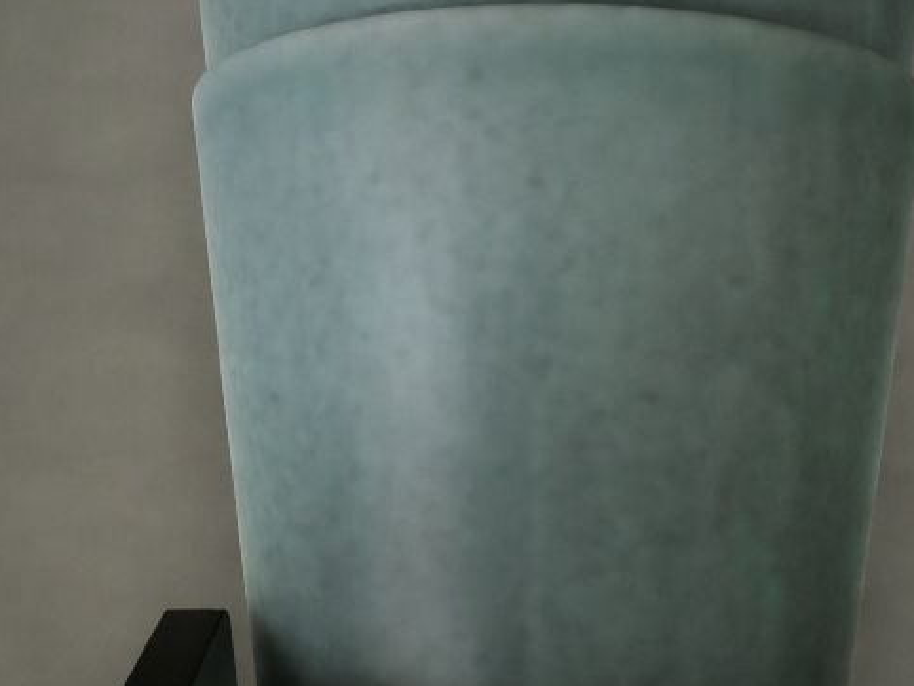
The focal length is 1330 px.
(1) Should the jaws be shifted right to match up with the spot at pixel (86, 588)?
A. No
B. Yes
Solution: A
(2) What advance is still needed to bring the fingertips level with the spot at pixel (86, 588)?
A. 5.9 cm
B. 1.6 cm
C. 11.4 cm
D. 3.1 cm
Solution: D
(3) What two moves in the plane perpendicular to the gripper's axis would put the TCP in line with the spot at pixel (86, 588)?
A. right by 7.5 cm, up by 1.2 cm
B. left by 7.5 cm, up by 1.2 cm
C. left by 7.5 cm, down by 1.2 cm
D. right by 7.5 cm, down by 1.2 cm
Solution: C
